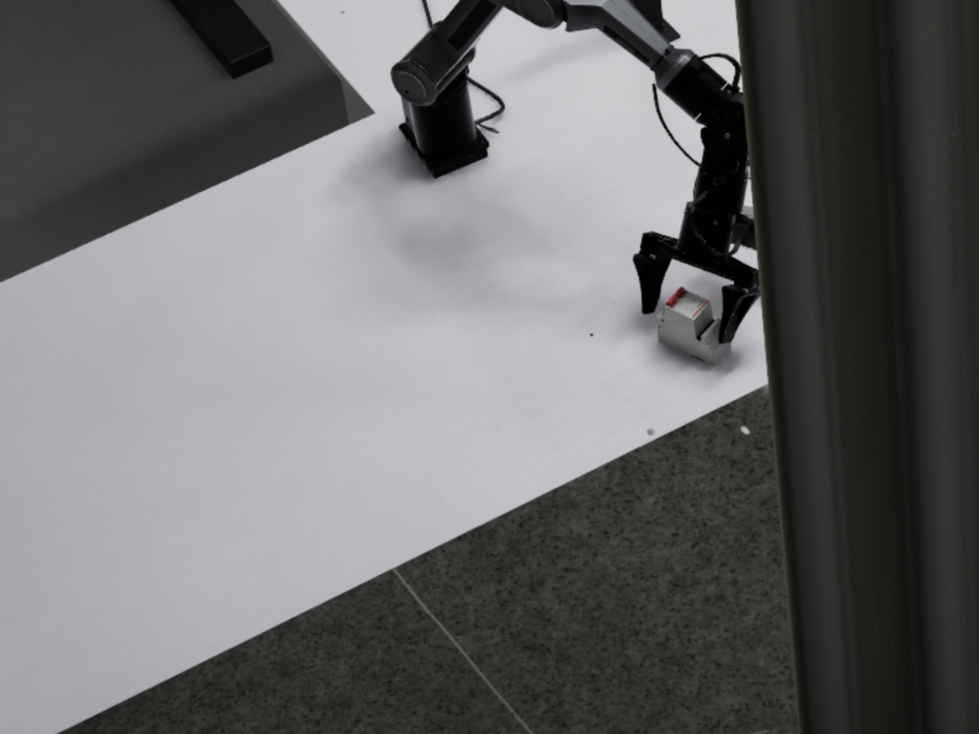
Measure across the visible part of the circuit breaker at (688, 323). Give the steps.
True span: about 8.8 cm
Opposite edges: (662, 310), (731, 346)
Span in pixels = sqrt((731 - 662)^2 + (346 - 310)^2) = 78 px
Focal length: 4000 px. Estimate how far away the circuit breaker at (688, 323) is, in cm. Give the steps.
Depth = focal length * true span / span in pixels = 4000 * 8.8 / 78 = 451.3 cm
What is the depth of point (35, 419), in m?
4.542
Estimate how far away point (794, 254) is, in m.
3.214
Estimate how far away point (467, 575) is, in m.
4.199
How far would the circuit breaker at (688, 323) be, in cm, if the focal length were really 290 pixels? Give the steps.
Depth = focal length * true span / span in pixels = 290 * 8.8 / 78 = 32.7 cm
